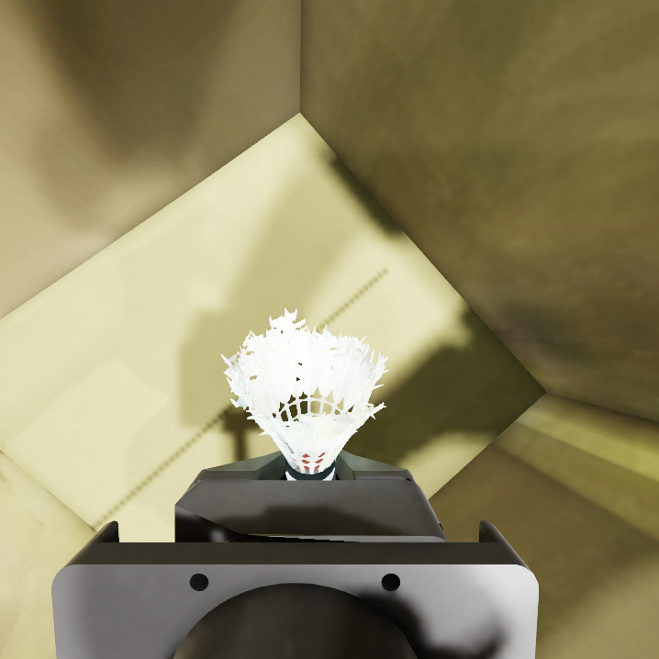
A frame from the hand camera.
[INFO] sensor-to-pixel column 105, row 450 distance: 0.226m
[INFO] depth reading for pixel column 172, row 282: 0.232m
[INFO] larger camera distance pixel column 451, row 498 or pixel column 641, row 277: Pixel column 451, row 498
